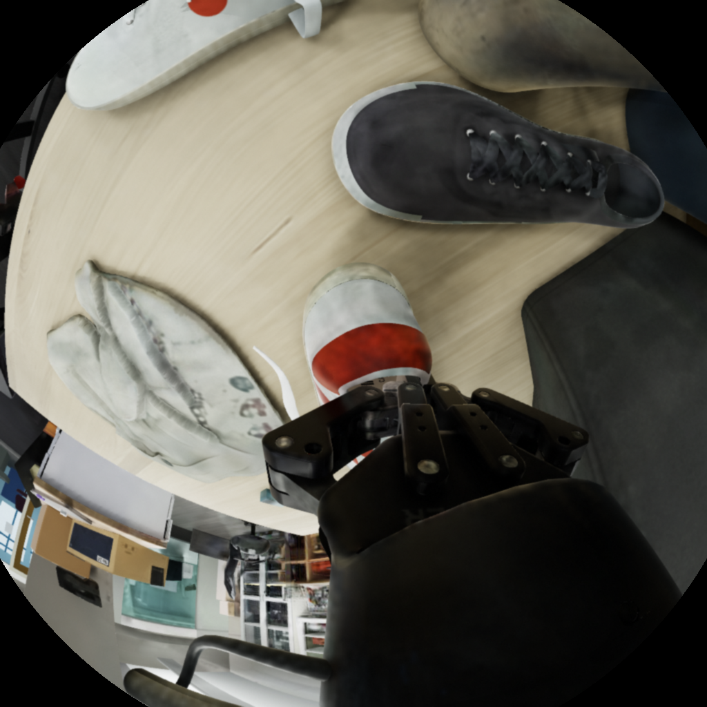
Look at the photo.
the point at <212, 360> distance from viewpoint:
0.223 m
the point at <364, 515> range from camera:
0.061 m
depth of the dark grey shoe seen at <438, 158>:
0.116 m
the light grey cloth seen at <159, 378> range from camera:
0.205 m
Distance (the white shoe seen at <342, 346>, the point at <125, 266>):
0.199 m
real distance the dark grey shoe seen at <438, 158> to the light grey cloth seen at <159, 378>:
0.261 m
d(the point at <322, 147>, the point at <364, 515>):
0.185 m
